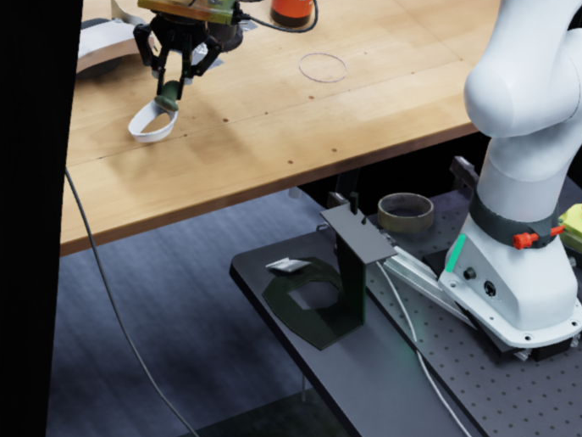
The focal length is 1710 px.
What distance separates the spot at pixel (x=365, y=206) from the camera? (in meters) Number only.
3.67
Tell me the distance from the viewpoint to the spot at pixel (x=336, y=152). (in meters) Number only.
2.62
Between the tape roll at (x=402, y=226) and the spot at pixel (x=148, y=396), what's the distance? (in meters) Number only.
1.02
is the camera less than 6 metres away from the spot at pixel (x=290, y=38)
Answer yes or no.
yes
How far off is the green handle at (x=156, y=107) from whoever took this picture? (in meters) Number only.
2.52
Find the real distance, not the image one, between the green handle at (x=156, y=107) and the spot at pixel (x=336, y=152). (in meters) Number only.
0.30
